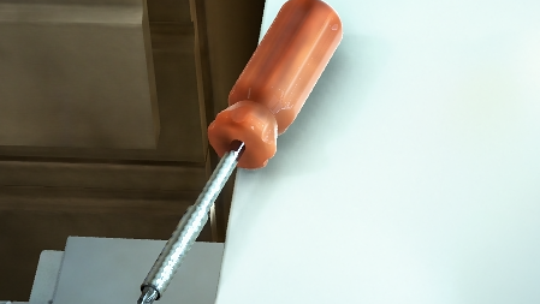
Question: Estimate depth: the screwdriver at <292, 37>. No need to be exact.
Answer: 45 inches

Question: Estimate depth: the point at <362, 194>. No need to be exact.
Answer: 44 inches

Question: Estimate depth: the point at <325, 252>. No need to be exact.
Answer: 43 inches

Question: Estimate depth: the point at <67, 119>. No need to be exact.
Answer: 59 inches

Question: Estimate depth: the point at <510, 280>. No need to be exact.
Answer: 42 inches

